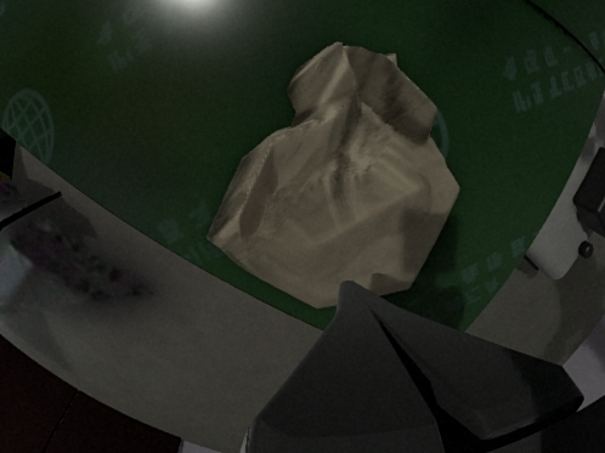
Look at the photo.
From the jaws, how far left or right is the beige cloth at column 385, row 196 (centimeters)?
3.9 centimeters right, roughly.
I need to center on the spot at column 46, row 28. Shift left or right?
Left, no doubt.
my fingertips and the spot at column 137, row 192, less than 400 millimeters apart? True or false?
True.
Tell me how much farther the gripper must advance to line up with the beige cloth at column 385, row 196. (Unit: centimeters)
Something like 9.2 centimeters.
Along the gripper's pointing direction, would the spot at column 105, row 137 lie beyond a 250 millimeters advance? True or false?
False.
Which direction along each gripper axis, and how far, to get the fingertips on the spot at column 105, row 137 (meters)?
Measured from the fingertips in the gripper's frame, the spot at column 105, row 137 lies 0.161 meters left, 0.051 meters up and 0.111 meters forward.
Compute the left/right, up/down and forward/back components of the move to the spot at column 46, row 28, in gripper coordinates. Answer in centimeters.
Move 22.4 centimeters left, 15.6 centimeters up and 11.0 centimeters forward.
